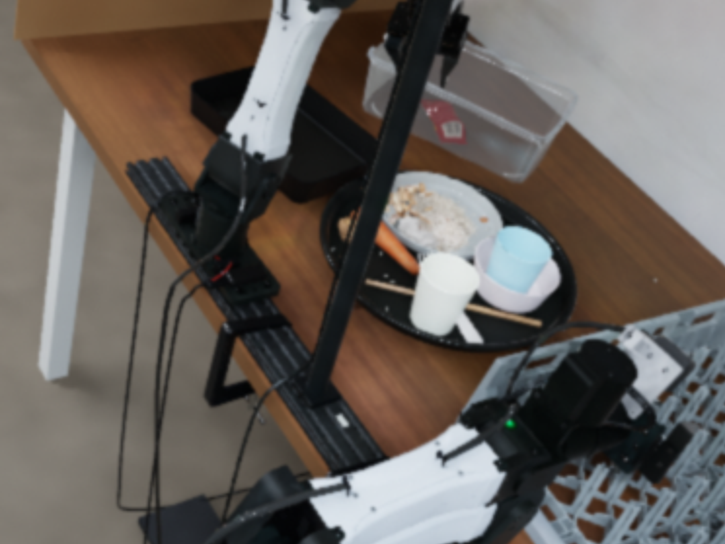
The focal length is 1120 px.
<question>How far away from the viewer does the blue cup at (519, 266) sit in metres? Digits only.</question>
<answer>1.43</answer>
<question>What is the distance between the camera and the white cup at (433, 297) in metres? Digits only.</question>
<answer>1.35</answer>
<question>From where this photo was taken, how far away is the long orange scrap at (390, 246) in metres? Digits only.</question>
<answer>1.49</answer>
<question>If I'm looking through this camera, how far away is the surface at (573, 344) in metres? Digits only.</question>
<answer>1.32</answer>
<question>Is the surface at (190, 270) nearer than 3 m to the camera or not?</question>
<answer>Yep</answer>
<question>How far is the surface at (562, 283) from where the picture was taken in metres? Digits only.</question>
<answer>1.55</answer>
